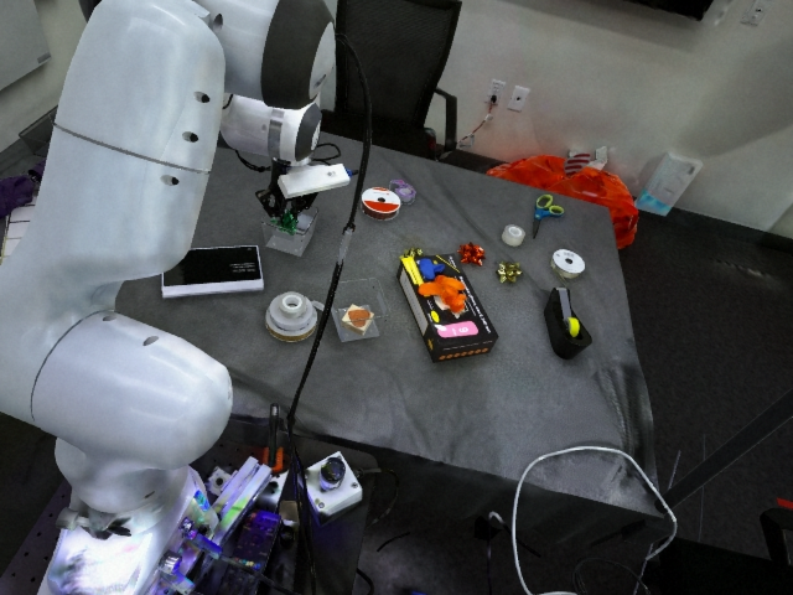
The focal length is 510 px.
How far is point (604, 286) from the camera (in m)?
1.262
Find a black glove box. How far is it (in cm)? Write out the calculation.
Position in the image: (446, 319)
Endpoints: (415, 319), (475, 293)
Apparent size = √((475 - 415)² + (319 - 293)²) = 65 px
Actual size ≈ 14.1 cm
Distance from the camera = focal length · actual size / apparent size = 510 · 14.1 / 65 = 110.6 cm
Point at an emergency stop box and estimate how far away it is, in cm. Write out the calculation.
Position in the image: (324, 481)
Endpoints: (319, 461), (348, 511)
Apparent size = √((348 - 319)² + (511 - 461)²) = 58 px
Actual size ≈ 8.4 cm
Distance from the camera = focal length · actual size / apparent size = 510 · 8.4 / 58 = 73.9 cm
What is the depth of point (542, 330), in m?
1.125
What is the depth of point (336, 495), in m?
0.749
